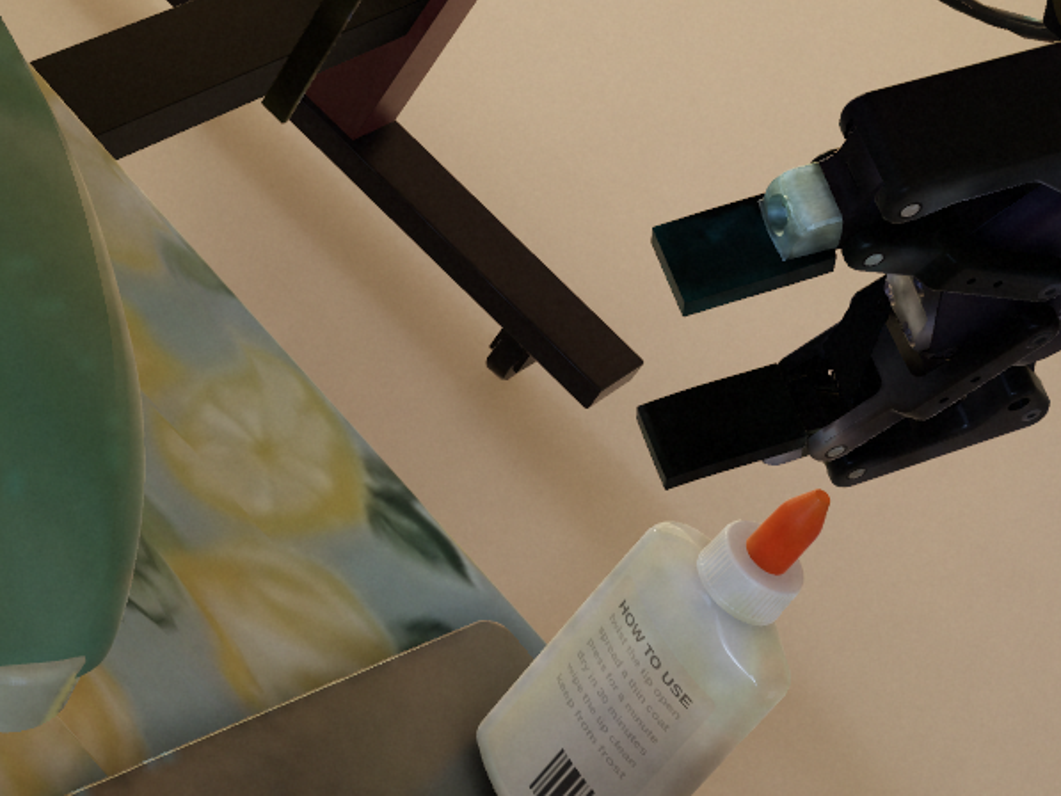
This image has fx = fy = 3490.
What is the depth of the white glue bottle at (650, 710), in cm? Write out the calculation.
Real size: about 6.2 cm
Edges: (561, 627), (714, 769)
Size in pixels = sqrt((714 - 561)^2 + (769 - 627)^2) = 209 px
Distance = focal length * real size / size in pixels = 3490 * 6.2 / 209 = 103.5 cm
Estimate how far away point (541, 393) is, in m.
2.53
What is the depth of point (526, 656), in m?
1.06
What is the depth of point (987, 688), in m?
2.60
